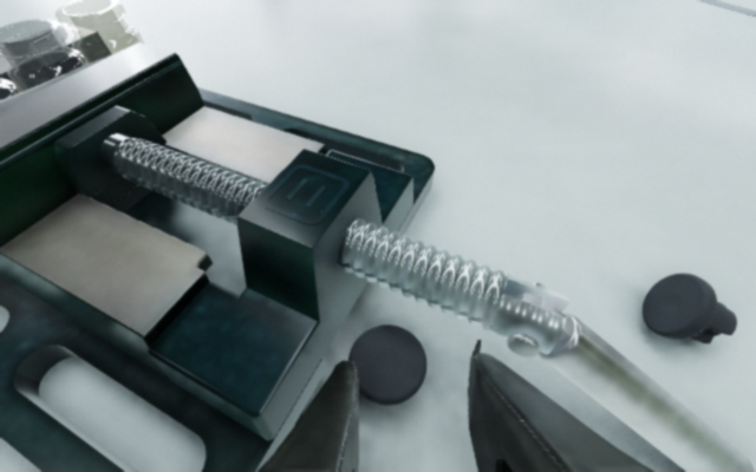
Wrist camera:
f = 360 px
Input: how far ahead along the gripper direction is the clear glass vial at (44, 45)
Report lengths in mm. Digits only.
Output: 58
Input: The black bench vise at (79, 242) closer than 200 mm to the fingertips? Answer yes or no.
Output: yes
Input: How far off is pixel (453, 57) from the fingertips in each gripper direction? Report lengths in mm.
Output: 37 to the right; 76 up; 178 forward
Input: What is the two-direction offset between the gripper axis and pixel (178, 146)? Report lengths in mm.
Output: 74 to the left; 40 up
Input: Forward distance along the gripper's pointing direction, fingertips to the black rubber stopper at (399, 364)? Report lengths in mm. Digits only.
Output: 8
Input: Can you tell me how I should move the hand, sideways, vertically and forward or back, to get to pixel (20, 260)? Report lengths in mm.
Output: 98 to the left; 18 up; 22 forward
